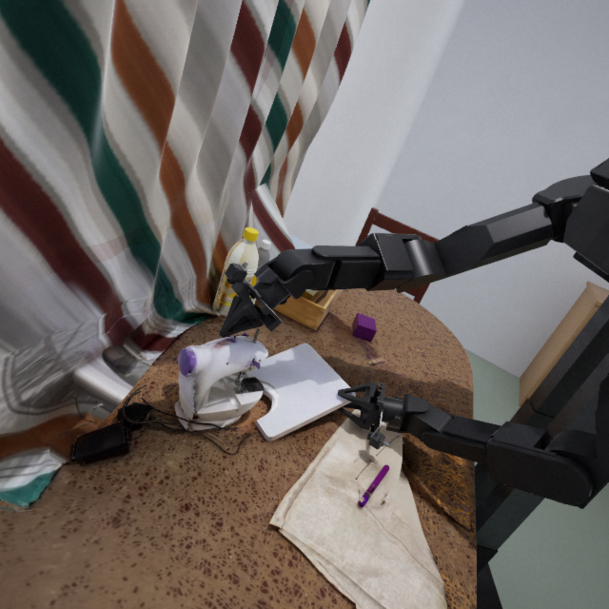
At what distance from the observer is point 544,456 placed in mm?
758

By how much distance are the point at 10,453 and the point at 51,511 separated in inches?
4.42

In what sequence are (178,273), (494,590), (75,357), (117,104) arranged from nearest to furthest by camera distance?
(117,104), (75,357), (178,273), (494,590)

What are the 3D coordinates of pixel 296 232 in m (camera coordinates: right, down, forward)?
(-0.039, -0.351, 2.171)

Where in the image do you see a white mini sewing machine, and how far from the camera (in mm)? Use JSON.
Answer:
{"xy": [225, 360], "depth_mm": 811}

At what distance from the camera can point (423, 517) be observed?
880 millimetres

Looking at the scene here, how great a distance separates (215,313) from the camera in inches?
48.73

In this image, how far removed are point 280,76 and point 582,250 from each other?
709 mm

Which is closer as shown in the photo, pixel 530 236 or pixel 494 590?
pixel 530 236

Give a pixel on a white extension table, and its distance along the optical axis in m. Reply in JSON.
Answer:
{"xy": [302, 375], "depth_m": 1.052}

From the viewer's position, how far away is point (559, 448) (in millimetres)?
760

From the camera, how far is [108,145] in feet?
2.13

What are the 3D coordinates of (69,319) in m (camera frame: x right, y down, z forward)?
(-0.382, 0.024, 0.724)

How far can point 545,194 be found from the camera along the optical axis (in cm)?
94.2

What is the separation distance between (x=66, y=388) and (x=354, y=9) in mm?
1229

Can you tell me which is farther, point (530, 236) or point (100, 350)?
point (530, 236)

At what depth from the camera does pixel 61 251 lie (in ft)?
2.10

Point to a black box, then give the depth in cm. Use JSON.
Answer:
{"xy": [106, 447], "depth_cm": 74.6}

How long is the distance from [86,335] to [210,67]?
19.74 inches

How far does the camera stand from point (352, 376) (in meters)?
1.21
